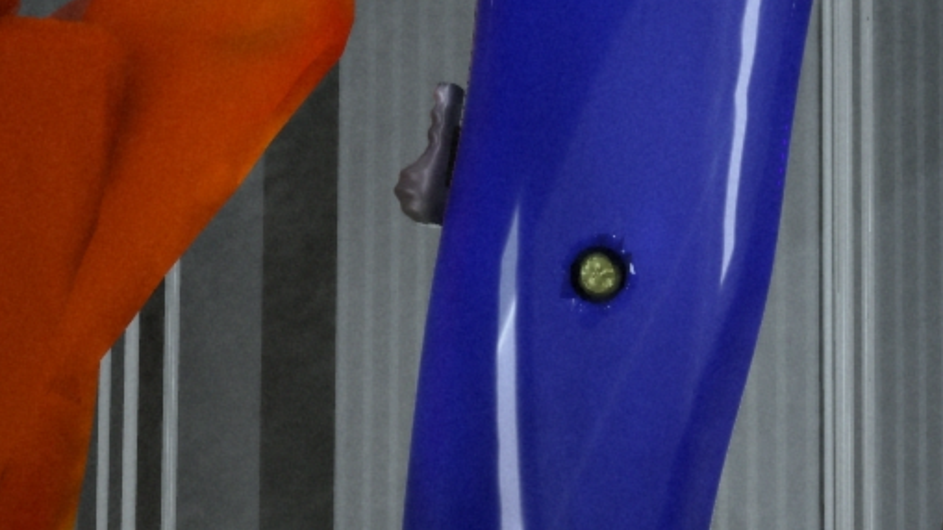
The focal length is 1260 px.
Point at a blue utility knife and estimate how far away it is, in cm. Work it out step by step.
Location: (551, 275)
Endpoints: (422, 342), (744, 391)
Size in pixels = √((744 − 422)² + (391 − 342)²) = 326 px
Physical size ≈ 3.2 cm
Distance from the camera = focal length × physical size ÷ size in pixels = 1260 × 3.2 ÷ 326 = 12.4 cm
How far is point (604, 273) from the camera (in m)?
0.122
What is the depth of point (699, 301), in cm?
12.1
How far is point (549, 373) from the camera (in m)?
0.121
